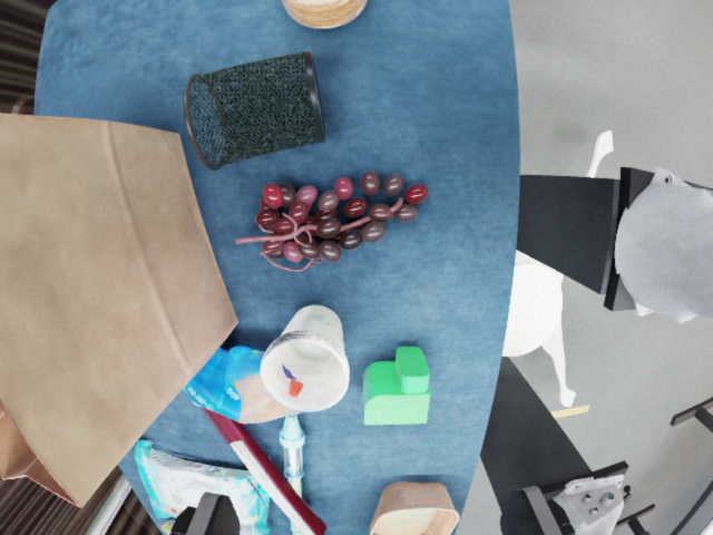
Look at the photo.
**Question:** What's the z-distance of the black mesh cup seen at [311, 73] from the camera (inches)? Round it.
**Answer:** Somewhere near 8 in.

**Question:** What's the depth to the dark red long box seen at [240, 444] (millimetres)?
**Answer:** Looks like 357 mm.

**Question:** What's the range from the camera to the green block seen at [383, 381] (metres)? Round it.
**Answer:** Estimated at 0.32 m.

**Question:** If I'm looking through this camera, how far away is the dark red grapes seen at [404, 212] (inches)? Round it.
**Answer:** About 12 in from the camera.

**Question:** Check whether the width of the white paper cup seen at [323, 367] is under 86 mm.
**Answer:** yes

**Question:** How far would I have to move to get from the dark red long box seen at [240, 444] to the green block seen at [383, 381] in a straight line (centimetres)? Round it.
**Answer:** ~20 cm

